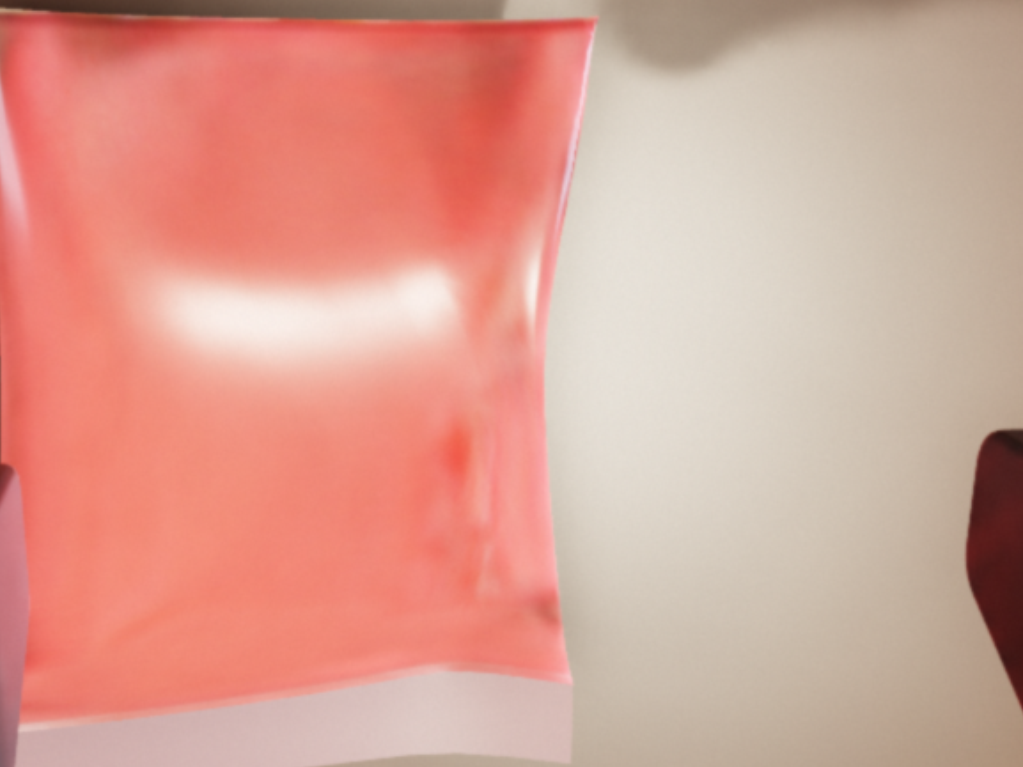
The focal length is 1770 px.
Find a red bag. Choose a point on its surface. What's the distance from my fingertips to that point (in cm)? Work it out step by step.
Where the fingertips would meet: pixel (500, 530), depth ≈ 11.0 cm
Red bag: pixel (295, 578), depth ≈ 14.9 cm
Forward = object depth − fingertip depth = 14.9 − 11.0 = 3.9 cm
Right of the fingertips ≈ -1.3 cm
Down from the fingertips ≈ 1.0 cm
Distance = √(forward² + right² + down²) = √(3.9² + (-1.3)² + 1.0²) = 4.2 cm
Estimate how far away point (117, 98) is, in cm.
13.2
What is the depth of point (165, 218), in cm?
13.2
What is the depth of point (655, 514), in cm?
16.5
